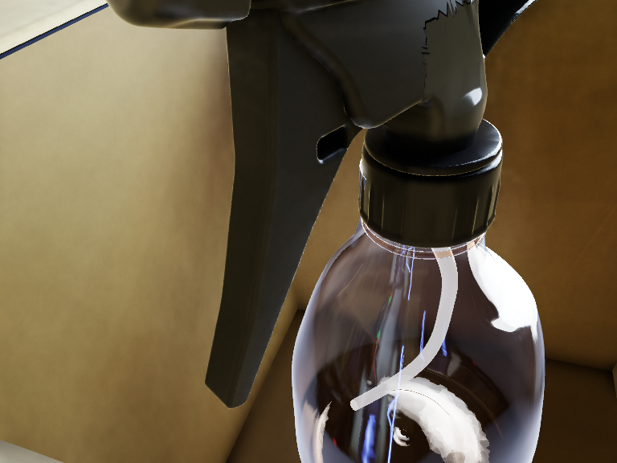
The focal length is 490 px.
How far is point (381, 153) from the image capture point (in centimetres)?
9.9

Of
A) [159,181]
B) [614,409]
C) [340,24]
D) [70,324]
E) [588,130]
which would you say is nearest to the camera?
[340,24]

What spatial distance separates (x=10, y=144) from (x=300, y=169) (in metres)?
0.047

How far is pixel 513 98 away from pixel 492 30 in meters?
0.056

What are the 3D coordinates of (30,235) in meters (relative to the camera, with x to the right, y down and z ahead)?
(-0.048, 0.001, 0.085)

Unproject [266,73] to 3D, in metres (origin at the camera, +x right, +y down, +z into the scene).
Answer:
(-0.005, -0.020, 0.062)

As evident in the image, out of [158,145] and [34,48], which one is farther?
[158,145]

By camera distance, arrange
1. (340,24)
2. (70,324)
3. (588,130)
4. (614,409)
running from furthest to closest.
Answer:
(614,409)
(588,130)
(70,324)
(340,24)

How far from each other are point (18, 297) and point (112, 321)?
27 millimetres

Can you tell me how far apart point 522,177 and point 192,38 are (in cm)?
11.0

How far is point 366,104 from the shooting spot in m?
0.074

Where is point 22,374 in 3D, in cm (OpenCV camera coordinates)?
(-5.1, 2.5, 8.8)

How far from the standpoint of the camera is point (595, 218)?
0.528 feet

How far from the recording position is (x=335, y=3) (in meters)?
0.061

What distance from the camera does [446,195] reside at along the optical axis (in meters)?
0.096

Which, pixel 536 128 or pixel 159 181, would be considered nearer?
pixel 159 181

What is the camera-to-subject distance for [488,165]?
97 millimetres

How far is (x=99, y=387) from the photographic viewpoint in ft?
0.354

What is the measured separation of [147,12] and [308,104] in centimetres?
2.5

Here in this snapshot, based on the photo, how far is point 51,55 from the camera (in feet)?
0.276

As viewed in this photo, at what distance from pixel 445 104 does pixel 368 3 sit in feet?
0.092

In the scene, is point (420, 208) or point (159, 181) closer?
point (420, 208)

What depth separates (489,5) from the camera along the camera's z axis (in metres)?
0.102
